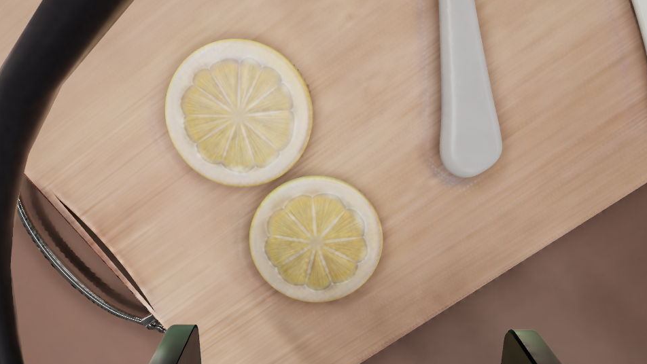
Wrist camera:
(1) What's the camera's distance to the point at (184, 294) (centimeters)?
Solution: 21.2 centimeters
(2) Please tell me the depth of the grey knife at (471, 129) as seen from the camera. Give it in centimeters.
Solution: 18.5 centimeters
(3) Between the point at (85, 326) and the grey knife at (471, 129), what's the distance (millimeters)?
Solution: 214 millimeters
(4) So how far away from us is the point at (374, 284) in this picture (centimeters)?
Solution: 21.0 centimeters
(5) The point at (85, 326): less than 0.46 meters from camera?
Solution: yes
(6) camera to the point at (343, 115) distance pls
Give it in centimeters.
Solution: 19.2 centimeters
